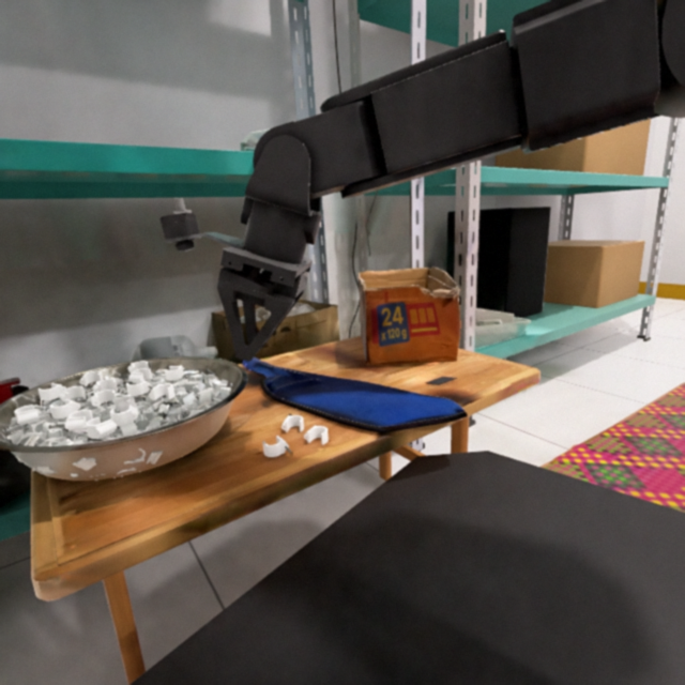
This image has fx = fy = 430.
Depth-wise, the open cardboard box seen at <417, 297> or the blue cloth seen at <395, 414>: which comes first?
The blue cloth

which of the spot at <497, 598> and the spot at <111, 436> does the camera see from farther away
The spot at <111, 436>

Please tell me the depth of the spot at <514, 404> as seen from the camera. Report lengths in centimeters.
124.3 cm

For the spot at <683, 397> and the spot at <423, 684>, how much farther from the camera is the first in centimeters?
95.6 cm

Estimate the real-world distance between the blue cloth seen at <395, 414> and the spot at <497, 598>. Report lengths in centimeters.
20.2 cm

